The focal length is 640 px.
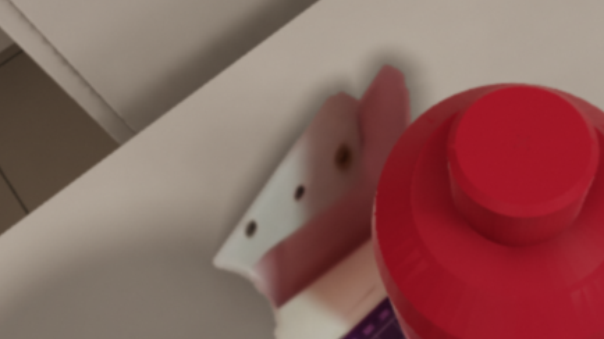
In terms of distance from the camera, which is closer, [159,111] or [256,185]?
[256,185]

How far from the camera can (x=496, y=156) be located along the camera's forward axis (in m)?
0.139

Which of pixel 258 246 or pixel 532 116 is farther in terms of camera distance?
pixel 258 246

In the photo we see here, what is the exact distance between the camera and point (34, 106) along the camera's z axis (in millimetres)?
1440

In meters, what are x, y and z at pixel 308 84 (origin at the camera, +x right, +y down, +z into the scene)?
(0.004, -0.050, 0.372)

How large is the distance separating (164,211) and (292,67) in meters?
0.110

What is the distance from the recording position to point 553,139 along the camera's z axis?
0.450ft

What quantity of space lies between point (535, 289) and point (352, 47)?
251 millimetres

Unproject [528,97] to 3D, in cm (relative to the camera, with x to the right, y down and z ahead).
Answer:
(5.3, -1.7, 14.3)

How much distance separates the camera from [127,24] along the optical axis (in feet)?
1.618

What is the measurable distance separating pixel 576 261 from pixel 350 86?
0.231 meters

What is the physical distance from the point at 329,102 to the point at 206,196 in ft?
0.279

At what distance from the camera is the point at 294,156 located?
1.154 ft

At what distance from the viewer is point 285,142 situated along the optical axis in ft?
1.171

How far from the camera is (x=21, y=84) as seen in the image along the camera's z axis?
1.478 meters

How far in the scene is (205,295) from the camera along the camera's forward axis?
1.074ft
